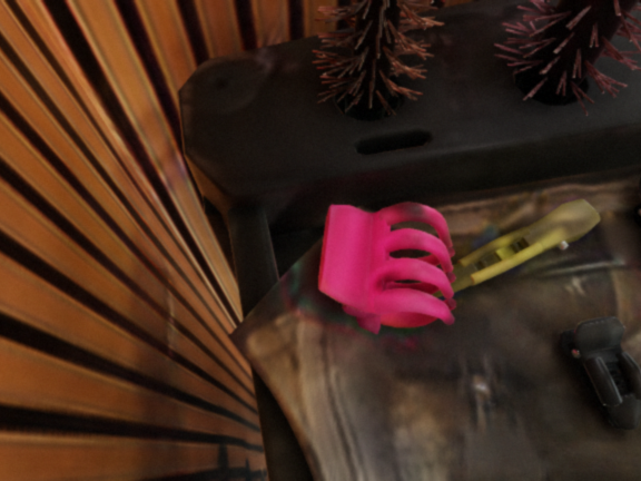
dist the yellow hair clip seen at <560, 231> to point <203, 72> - 16 cm
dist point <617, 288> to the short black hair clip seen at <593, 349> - 3 cm
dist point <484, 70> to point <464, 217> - 6 cm
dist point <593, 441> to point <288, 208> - 13 cm
